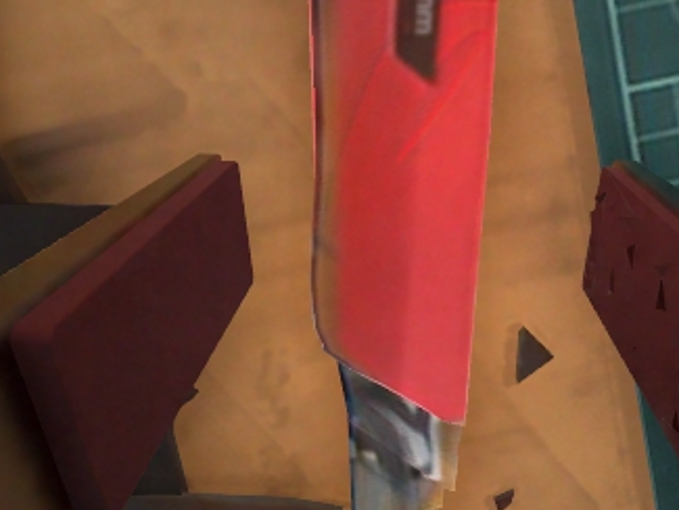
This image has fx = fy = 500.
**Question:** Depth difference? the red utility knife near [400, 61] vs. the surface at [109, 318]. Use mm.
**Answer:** 34

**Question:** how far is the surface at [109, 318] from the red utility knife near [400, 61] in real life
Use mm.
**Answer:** 60

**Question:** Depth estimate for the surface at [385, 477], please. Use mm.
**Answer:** 113

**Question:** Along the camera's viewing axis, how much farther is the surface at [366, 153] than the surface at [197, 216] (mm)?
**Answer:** 23

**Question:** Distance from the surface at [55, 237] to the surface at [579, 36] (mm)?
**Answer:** 111

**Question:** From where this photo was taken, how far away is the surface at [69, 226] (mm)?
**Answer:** 107

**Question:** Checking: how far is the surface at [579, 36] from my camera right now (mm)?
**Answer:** 90

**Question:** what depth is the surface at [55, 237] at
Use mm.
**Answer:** 108

